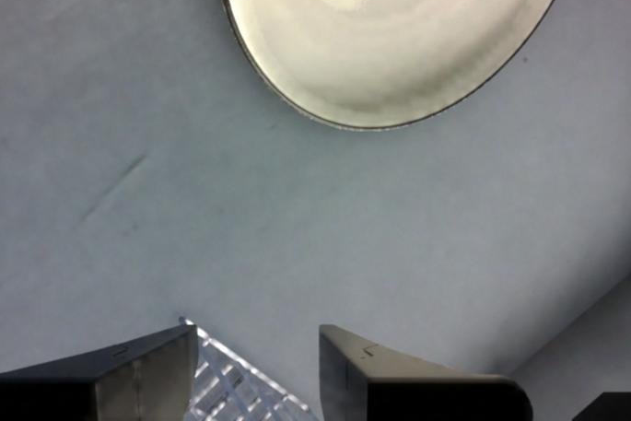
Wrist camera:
Question: to point at the silver wire rack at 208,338 how must the gripper move in left right and up down
[cm]
Answer: 3.3 to the left, 7.8 down

Question: to point at the spot at 340,44 how must the gripper move in left right and up down
[cm]
Answer: 2.6 to the right, 6.0 up

Question: What's the remaining forward stroke to the silver wire rack (cm)?
Answer: 14.3

Question: If the gripper moves 7.4 centimeters in the direction it points, is it still short of the spot at 340,44, or not?
Answer: Yes

Question: Guess how far the spot at 616,248 is from the lens. [cm]
Answer: 55.4

